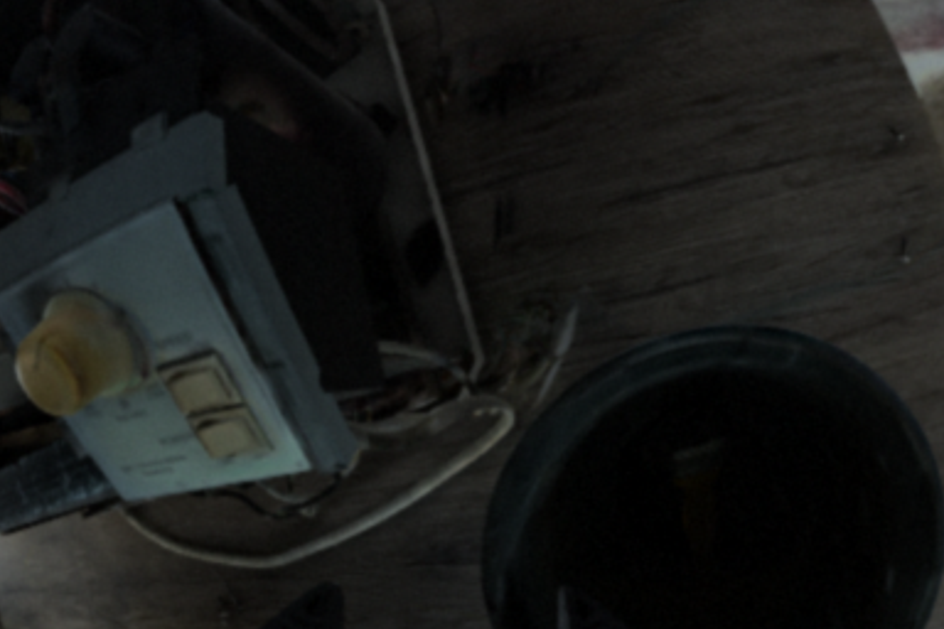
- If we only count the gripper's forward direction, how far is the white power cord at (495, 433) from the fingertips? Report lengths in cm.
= 20.8
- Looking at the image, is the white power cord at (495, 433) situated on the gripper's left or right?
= right
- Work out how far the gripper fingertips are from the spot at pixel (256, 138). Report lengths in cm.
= 13.1
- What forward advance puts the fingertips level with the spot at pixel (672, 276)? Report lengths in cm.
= 26.2
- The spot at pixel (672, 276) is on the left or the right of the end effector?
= right
